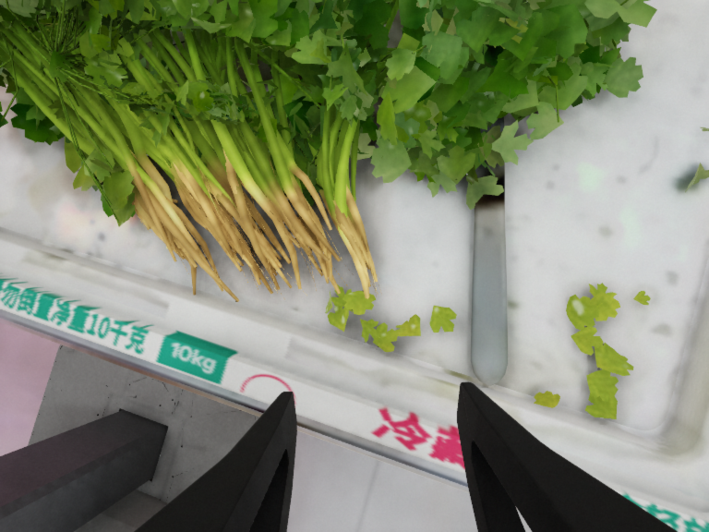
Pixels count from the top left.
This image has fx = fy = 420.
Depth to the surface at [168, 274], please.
Approximately 0.250 m
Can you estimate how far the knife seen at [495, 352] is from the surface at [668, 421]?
Approximately 0.090 m
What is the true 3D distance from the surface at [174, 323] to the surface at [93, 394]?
Approximately 0.894 m
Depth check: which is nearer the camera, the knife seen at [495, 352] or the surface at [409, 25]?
The surface at [409, 25]
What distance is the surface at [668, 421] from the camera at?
Approximately 0.207 m
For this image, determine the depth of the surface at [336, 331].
Approximately 0.234 m
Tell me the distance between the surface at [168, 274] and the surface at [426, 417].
Approximately 0.168 m
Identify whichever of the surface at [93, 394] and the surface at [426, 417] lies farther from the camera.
The surface at [93, 394]
